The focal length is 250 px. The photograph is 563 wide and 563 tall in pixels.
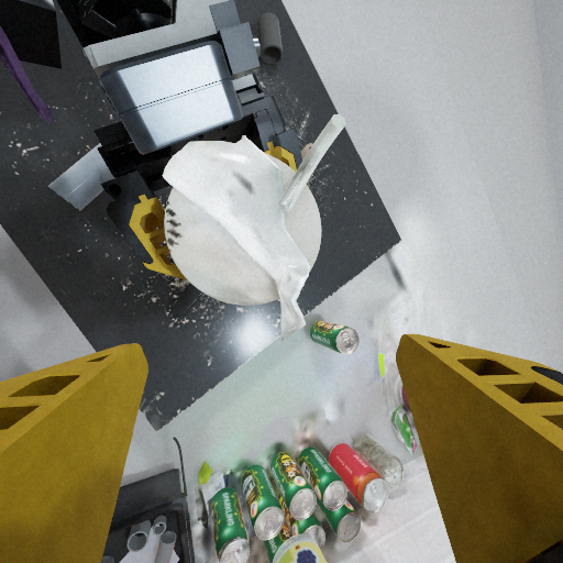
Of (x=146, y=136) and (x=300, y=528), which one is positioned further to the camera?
(x=300, y=528)

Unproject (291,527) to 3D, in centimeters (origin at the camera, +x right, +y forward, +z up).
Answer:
(2.0, 48.9, -47.1)

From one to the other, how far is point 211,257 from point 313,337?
494mm

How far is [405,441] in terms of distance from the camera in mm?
686

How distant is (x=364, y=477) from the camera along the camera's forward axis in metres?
0.52

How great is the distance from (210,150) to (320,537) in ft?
2.14

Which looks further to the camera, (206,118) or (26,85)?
(26,85)

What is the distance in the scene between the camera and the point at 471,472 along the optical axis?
0.199 feet

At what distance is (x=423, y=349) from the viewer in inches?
3.16

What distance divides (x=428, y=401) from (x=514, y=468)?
2.9cm

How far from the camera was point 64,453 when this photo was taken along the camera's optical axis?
0.06 meters

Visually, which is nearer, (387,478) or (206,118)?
(206,118)

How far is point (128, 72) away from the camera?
0.08 m

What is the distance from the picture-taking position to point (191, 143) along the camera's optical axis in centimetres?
12.0

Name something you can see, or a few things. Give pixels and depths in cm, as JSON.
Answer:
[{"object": "gray pipe socket", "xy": [271, 34], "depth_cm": 34.2}, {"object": "green can", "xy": [306, 500], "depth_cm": 46.8}, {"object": "red can", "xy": [351, 476], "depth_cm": 53.5}]

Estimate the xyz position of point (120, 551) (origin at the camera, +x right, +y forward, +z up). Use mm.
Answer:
(-263, 416, -441)

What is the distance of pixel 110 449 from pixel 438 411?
9.4cm

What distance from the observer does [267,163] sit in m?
0.13
